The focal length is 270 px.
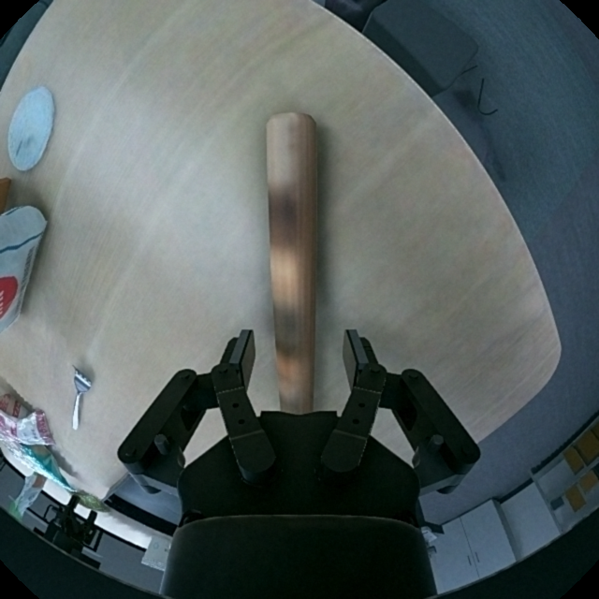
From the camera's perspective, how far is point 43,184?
0.463 feet

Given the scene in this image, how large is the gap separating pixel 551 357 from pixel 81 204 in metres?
0.482

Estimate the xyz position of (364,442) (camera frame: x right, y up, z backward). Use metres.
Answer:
(0.021, -0.047, -0.079)

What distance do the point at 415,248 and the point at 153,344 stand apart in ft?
0.698

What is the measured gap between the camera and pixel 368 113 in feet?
0.440

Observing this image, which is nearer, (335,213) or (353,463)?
(353,463)

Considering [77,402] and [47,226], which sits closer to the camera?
[47,226]

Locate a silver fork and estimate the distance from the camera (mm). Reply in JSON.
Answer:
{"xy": [82, 384], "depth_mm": 224}

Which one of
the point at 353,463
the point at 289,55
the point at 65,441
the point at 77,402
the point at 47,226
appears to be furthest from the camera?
the point at 65,441

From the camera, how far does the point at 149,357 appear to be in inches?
8.19

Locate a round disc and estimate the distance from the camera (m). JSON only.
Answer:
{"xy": [36, 146], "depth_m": 0.124}

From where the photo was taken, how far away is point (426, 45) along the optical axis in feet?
1.092

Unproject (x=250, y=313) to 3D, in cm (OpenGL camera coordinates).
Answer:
(-3.4, -1.0, -18.9)

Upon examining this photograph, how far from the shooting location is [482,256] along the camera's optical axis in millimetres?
171

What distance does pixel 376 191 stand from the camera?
155mm

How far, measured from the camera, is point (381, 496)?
0.220ft

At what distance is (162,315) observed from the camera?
0.625 ft

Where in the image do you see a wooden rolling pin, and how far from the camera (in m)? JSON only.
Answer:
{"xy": [290, 311], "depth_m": 0.158}

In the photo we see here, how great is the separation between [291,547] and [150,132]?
0.678 ft

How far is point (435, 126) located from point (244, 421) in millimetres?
193
